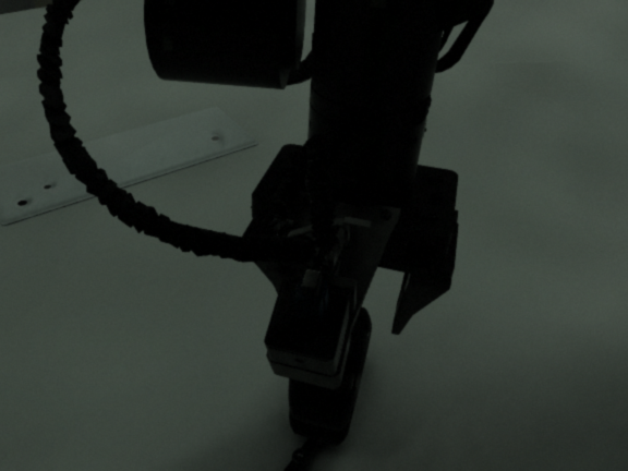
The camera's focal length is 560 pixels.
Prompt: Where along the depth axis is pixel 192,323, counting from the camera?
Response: 0.461 meters

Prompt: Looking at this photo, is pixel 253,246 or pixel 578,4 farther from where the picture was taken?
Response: Pixel 578,4

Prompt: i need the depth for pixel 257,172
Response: 0.632 meters

